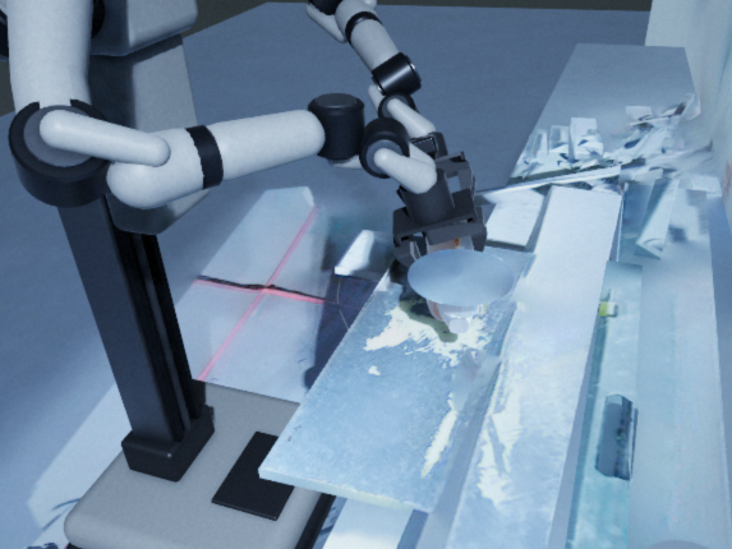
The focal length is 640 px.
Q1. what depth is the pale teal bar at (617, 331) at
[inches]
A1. Roughly 32.0 inches

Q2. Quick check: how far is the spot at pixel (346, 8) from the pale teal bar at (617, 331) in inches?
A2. Roughly 27.4 inches

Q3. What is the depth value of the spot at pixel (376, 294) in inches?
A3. Roughly 37.1 inches

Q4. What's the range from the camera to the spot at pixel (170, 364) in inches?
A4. Roughly 50.6 inches

